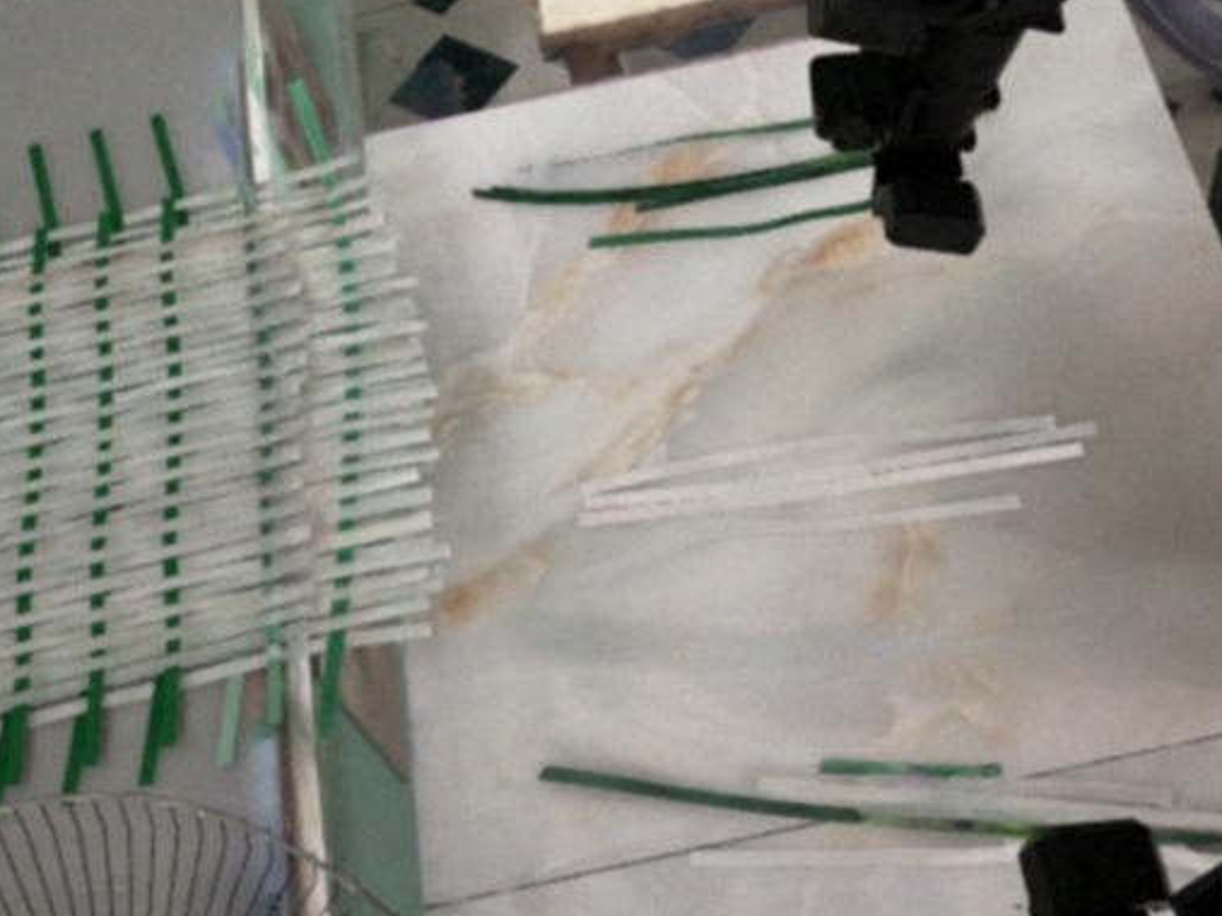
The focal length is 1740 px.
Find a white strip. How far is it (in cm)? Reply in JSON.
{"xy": [712, 507], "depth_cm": 115.3}
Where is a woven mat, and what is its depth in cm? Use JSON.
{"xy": [15, 676], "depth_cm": 101.4}
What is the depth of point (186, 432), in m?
1.098
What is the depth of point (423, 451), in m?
1.073
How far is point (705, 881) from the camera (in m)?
1.027
